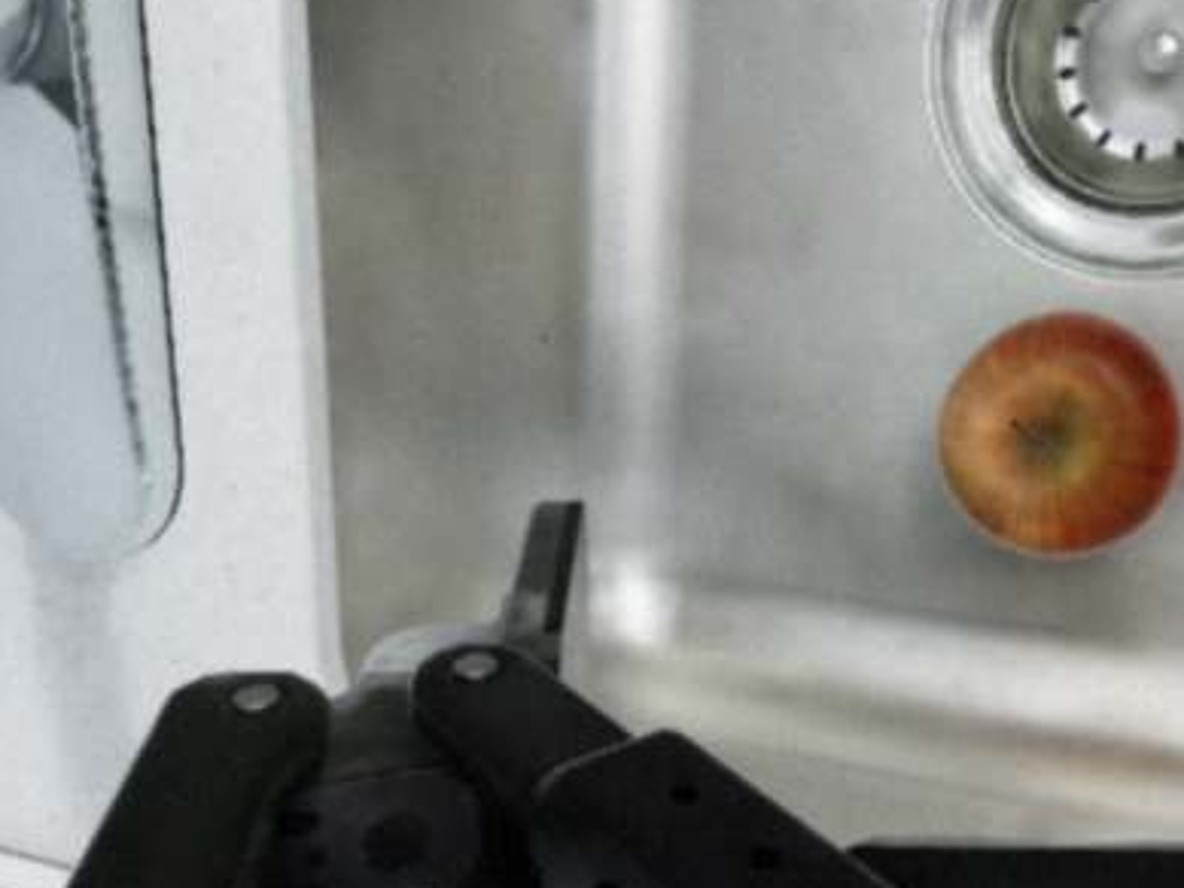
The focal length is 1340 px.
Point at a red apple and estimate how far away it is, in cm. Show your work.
Pixel: (1054, 387)
Edge pixels: (1059, 310), (1059, 555)
Apparent size = 555 − 310 = 245 px
Actual size ≈ 6.1 cm
Distance from the camera = focal length × actual size / apparent size = 1340 × 6.1 / 245 = 33.4 cm
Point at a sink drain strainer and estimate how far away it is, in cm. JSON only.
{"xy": [1103, 25], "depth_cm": 37.4}
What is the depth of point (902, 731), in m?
0.403
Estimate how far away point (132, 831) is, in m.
0.096
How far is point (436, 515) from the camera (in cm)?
36.5
